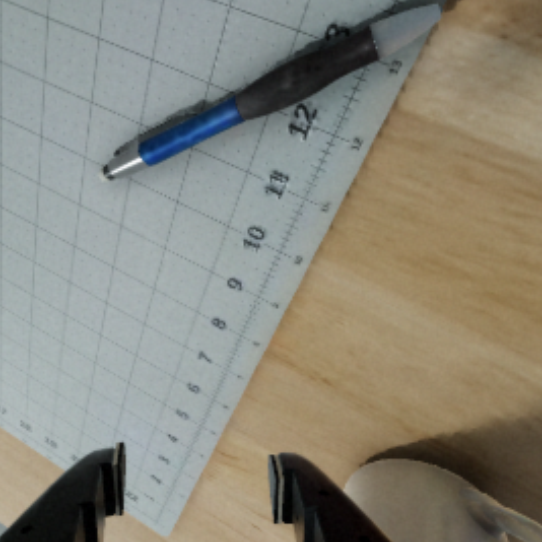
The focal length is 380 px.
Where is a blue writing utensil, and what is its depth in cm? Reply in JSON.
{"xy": [283, 90], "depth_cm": 12.1}
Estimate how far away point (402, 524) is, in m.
0.148
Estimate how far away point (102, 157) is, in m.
0.174
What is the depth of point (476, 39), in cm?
11.1
